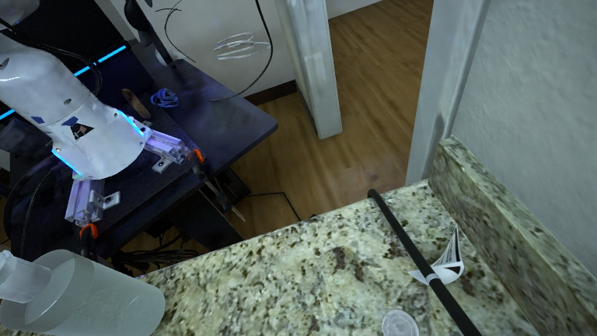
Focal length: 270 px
### Looking at this photo, what's the depth of pixel column 47, row 53? Roughly is fine. Tell me briefly.
Pixel column 47, row 53 has a depth from the camera of 46 cm.

### Looking at this photo, what's the depth of pixel column 275, row 329? Roughly is fine. Tell me briefly.
Pixel column 275, row 329 has a depth from the camera of 26 cm.

### Looking at this photo, what's the depth of pixel column 7, row 73? Roughly is fine. Tell me briefly.
Pixel column 7, row 73 has a depth from the camera of 41 cm.

### Looking at this photo, what's the depth of pixel column 99, row 38? Roughly is fine. Tell me briefly.
Pixel column 99, row 38 has a depth from the camera of 78 cm.

### Looking at this photo, what's the depth of pixel column 483, row 286? Roughly is fine. Tell me briefly.
Pixel column 483, row 286 has a depth from the camera of 25 cm.

### Looking at this photo, what's the depth of pixel column 289, row 281? Roughly is fine. Tell me briefly.
Pixel column 289, row 281 has a depth from the camera of 29 cm.

### what is distance of pixel column 143, row 51 to the camera
Roughly is fine. Tell me briefly.
In this image, the depth of pixel column 143, row 51 is roughly 114 cm.

### I'd like to know the distance between pixel column 143, row 51 and pixel column 99, row 38. Roughly is fine. Tell me briefly.
A string stretched from pixel column 143, row 51 to pixel column 99, row 38 would measure 38 cm.

